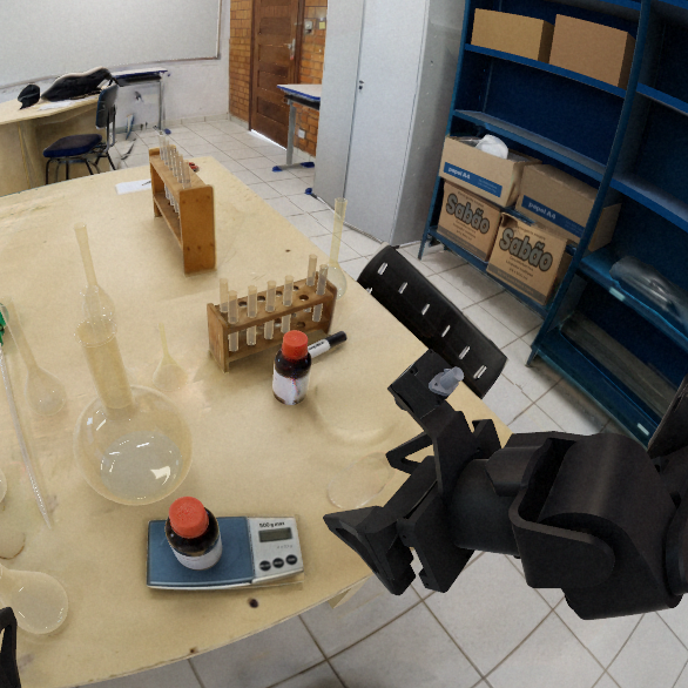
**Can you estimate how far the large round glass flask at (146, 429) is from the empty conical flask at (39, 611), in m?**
Straight line: 0.21 metres.

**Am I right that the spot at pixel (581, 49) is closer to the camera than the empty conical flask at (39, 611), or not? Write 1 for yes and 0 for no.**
0

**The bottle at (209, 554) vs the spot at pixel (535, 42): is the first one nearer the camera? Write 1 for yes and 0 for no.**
1

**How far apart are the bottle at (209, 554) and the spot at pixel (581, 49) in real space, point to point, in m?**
Roughly 1.94 metres.

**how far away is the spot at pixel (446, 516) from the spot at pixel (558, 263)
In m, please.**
Straight line: 1.78 metres.

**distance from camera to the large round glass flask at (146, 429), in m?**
Its depth is about 0.35 metres.

